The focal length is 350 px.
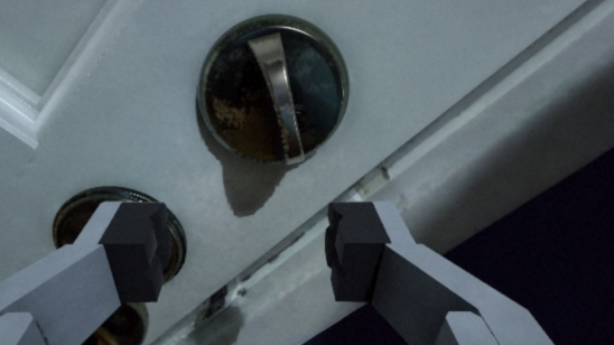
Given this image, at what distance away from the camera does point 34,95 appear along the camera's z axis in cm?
14.9

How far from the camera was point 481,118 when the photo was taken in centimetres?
16.2

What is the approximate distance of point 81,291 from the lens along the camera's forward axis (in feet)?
0.209

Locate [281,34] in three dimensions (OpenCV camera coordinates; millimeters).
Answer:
(-10, -51, 129)

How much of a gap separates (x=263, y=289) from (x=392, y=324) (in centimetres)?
12.6

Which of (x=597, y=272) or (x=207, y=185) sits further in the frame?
(x=597, y=272)

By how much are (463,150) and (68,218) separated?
0.183 metres

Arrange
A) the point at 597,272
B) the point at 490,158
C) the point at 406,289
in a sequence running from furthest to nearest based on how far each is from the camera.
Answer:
the point at 597,272 → the point at 490,158 → the point at 406,289

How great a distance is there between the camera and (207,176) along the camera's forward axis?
0.164 metres

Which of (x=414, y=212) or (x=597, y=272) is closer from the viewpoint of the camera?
(x=414, y=212)

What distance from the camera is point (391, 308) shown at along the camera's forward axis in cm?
7.7

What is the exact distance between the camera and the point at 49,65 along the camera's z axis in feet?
0.476

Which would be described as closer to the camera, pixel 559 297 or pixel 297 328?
pixel 297 328

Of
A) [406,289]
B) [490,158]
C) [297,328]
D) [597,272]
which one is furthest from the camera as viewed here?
[597,272]

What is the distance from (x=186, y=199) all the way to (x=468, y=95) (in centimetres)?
13.9

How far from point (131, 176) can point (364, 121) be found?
0.366 ft

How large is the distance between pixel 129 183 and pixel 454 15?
157 millimetres

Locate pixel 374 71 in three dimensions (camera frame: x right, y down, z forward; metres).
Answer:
(0.027, -0.042, 0.149)

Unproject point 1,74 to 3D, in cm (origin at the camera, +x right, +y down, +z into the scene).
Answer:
(-13.8, -4.4, 14.1)

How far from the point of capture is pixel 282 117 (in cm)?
11.8

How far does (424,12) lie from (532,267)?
159mm

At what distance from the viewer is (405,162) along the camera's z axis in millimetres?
172

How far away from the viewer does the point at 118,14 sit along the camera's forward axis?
12.8cm
